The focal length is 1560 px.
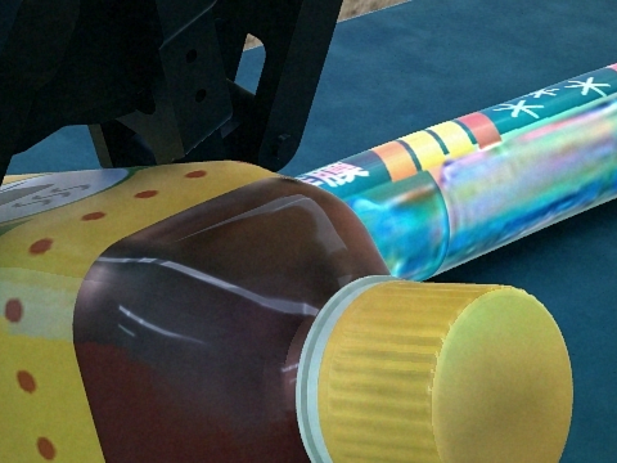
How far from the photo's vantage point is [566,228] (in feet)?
1.770

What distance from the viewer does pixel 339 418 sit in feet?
0.665

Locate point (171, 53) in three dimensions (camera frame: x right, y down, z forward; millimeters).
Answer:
(-22, -29, 251)

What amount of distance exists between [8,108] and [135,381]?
0.046 metres

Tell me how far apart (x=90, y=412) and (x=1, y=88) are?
0.049 m

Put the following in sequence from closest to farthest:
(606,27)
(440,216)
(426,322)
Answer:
1. (426,322)
2. (440,216)
3. (606,27)

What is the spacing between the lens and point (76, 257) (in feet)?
0.731

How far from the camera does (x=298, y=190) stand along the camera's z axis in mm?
237

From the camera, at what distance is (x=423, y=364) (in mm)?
194

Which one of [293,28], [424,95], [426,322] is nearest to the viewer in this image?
[426,322]

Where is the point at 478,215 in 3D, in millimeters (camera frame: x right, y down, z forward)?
(52, -5, 482)

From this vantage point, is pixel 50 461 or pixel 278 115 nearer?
pixel 50 461

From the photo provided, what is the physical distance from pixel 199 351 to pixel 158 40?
0.058 metres

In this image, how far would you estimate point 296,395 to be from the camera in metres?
0.207

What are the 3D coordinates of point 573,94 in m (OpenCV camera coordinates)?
(0.089, -0.046, 0.527)

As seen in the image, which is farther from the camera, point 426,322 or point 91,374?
point 91,374

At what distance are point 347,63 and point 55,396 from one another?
0.432m

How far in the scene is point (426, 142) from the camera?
0.486 m

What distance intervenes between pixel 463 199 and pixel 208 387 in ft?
0.898

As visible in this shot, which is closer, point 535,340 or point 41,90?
point 535,340

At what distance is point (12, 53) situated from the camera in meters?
0.221

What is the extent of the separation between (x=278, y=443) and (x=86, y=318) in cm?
3.2

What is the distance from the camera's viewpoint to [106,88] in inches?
9.94
